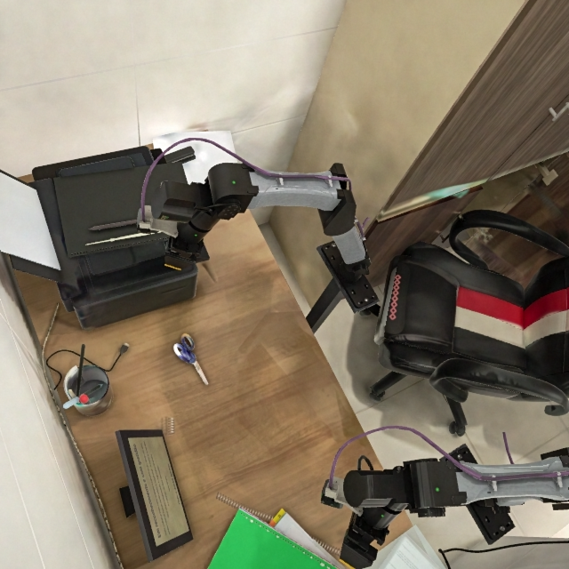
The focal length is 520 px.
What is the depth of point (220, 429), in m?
1.174
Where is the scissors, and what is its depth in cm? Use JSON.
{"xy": [187, 354], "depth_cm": 122.1}
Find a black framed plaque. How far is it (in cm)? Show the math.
Location: (149, 507)
Opposite edges: (131, 429), (167, 553)
Apparent span = √((167 − 131)² + (553 − 429)²) = 129 px
Actual span ≈ 23.4 cm
Depth = focal length × actual span / apparent span = 520 × 23.4 / 129 = 94.3 cm
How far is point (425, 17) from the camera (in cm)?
111.5
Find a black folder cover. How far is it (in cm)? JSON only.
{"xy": [101, 201], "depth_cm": 118.9}
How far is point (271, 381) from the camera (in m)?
1.246
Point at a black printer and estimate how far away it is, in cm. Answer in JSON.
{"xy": [94, 296], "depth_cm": 110.1}
